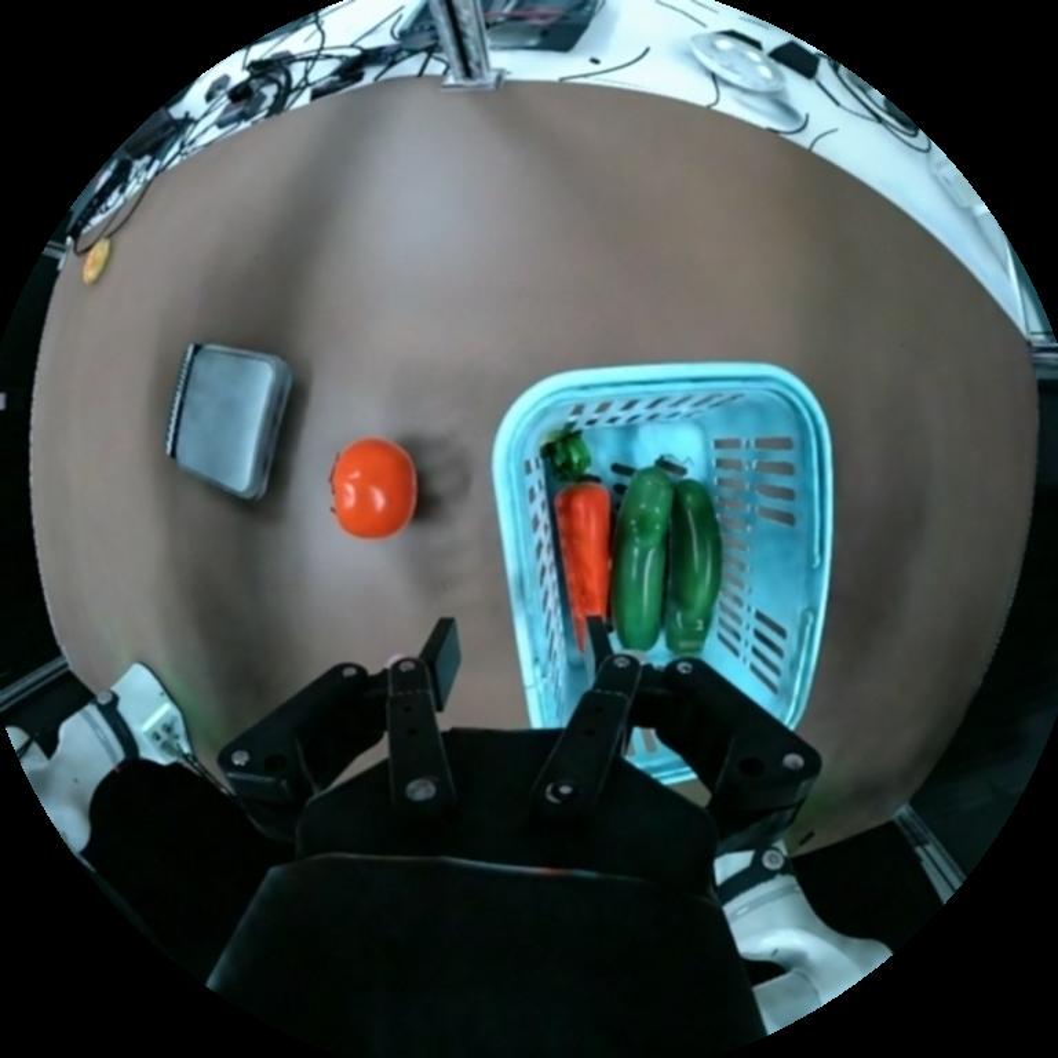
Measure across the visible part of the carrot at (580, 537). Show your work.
Real span ≈ 4.3 cm
Endpoints: (560, 542), (609, 532)
Apparent span = √((609 − 560)² + (542 − 532)²) = 50 px
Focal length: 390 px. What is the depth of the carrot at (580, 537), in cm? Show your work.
Distance = focal length × real span ÷ apparent span = 390 × 4.3 ÷ 50 = 33.5 cm
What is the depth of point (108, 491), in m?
0.36
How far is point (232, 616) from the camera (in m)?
0.39
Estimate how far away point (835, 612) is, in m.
0.35
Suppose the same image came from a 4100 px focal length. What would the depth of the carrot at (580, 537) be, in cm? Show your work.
Distance = focal length × real span ÷ apparent span = 4100 × 4.3 ÷ 50 = 352.6 cm
